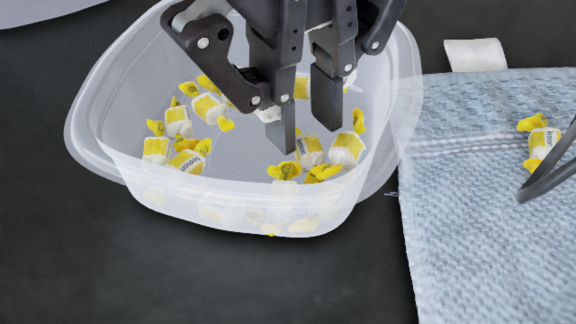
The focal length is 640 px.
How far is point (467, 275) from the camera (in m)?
0.300
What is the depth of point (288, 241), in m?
0.329
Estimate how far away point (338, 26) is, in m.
0.307
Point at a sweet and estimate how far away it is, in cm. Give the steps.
Location: (182, 126)
Edge pixels: (166, 130), (190, 120)
Apparent span = sqrt((190 - 166)^2 + (130 - 120)^2) = 26 px
Real span ≈ 1.5 cm
Depth = focal length * real span / apparent span = 640 * 1.5 / 26 = 36.9 cm
